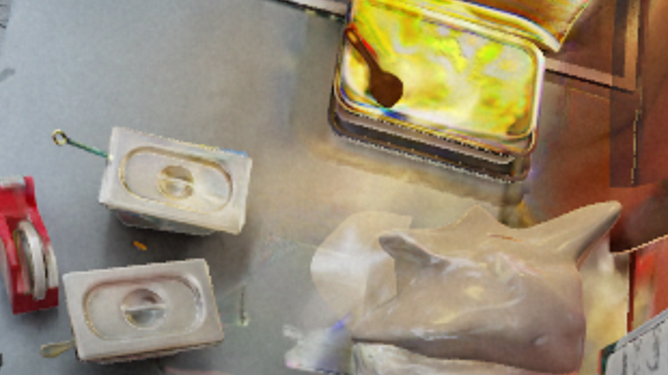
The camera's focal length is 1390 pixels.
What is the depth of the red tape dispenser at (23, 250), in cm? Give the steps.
Actual size ~ 17.1 cm
Edges: (4, 176), (40, 310)
Size in the image = sqrt((40 - 4)**2 + (310 - 176)**2) = 139 px
Depth = focal length * actual size / size in the image = 1390 * 17.1 / 139 = 171.0 cm
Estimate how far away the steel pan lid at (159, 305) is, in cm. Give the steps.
Actual size ~ 17.9 cm
Edges: (71, 318), (215, 298)
Size in the image = sqrt((215 - 71)**2 + (318 - 298)**2) = 145 px
Depth = focal length * actual size / size in the image = 1390 * 17.9 / 145 = 171.6 cm
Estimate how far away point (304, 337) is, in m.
1.879
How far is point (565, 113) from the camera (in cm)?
214.4
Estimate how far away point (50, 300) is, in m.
1.757
